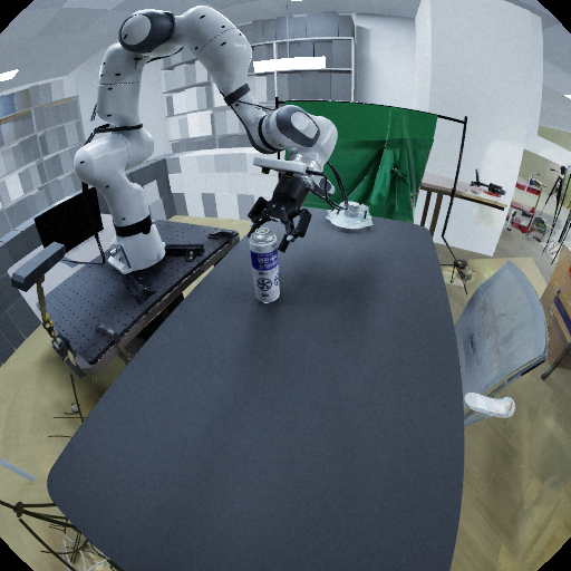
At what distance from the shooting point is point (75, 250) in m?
0.931

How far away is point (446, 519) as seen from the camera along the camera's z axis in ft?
0.749

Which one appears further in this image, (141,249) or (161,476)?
(141,249)

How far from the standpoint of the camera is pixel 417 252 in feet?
2.689

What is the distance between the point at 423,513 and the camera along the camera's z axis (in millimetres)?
247

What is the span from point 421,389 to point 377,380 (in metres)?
0.090

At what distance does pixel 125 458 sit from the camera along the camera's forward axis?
32.1cm

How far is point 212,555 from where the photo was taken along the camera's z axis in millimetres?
214

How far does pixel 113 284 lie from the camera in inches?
26.88

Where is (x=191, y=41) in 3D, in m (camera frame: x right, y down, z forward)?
(-0.189, -0.490, 0.340)

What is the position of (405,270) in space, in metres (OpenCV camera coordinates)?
(0.363, -0.046, 0.736)

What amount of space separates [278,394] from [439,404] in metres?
0.306

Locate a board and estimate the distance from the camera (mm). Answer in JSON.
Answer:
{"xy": [366, 224], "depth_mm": 941}

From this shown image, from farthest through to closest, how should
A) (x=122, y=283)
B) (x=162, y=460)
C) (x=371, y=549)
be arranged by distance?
(x=122, y=283), (x=162, y=460), (x=371, y=549)

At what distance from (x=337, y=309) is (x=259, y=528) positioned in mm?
485

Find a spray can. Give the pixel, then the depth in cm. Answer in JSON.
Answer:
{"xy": [269, 268], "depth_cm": 57.5}

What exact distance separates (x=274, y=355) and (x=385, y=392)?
228 mm

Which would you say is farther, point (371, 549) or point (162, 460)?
point (162, 460)

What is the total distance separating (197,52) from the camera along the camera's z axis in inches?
14.29
